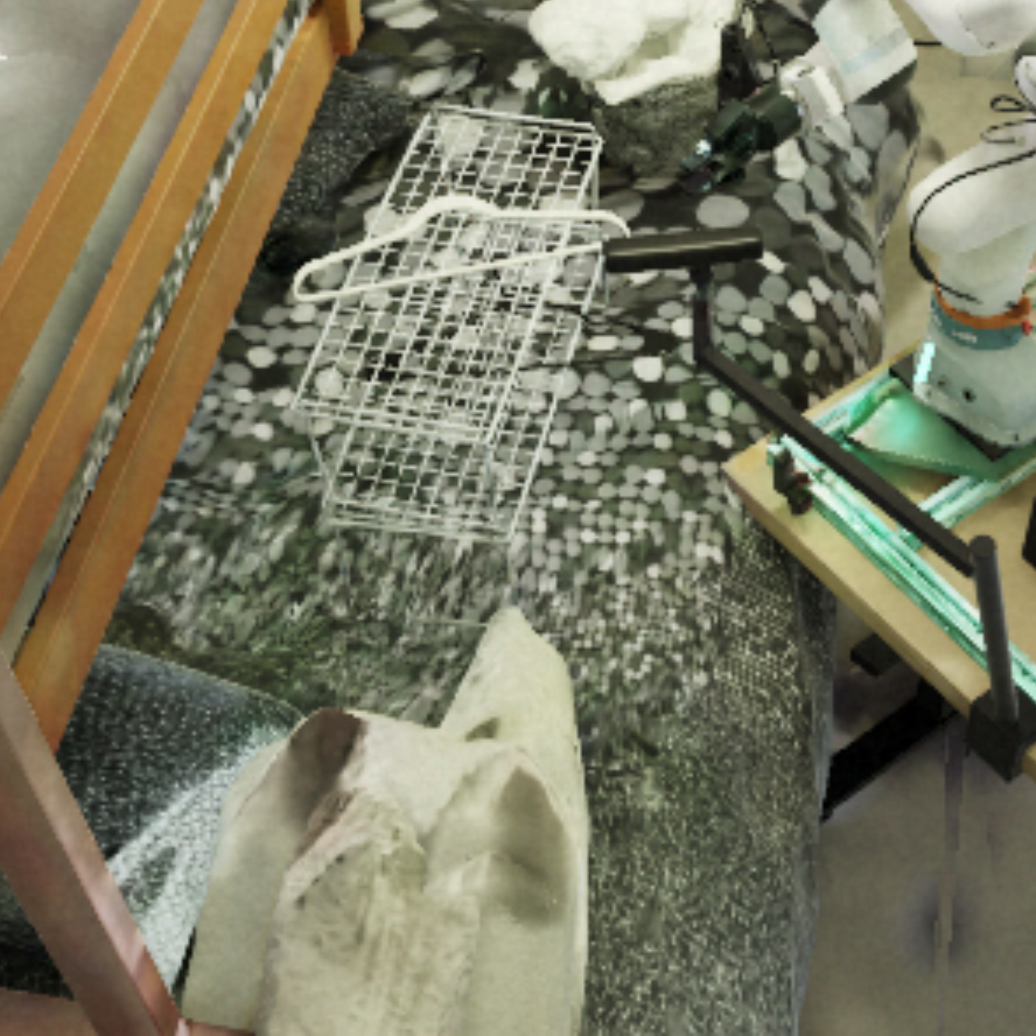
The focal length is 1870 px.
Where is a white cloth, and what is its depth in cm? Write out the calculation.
Pixel: (642, 33)
Edges: (553, 61), (734, 0)
Apparent span = sqrt((734 - 553)^2 + (61 - 0)^2) = 191 px
Actual span: about 28.1 cm
Distance = focal length * actual span / apparent span = 1870 * 28.1 / 191 = 275.1 cm
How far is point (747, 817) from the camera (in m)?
2.319
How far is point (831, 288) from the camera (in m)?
2.919
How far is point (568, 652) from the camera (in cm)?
235.4
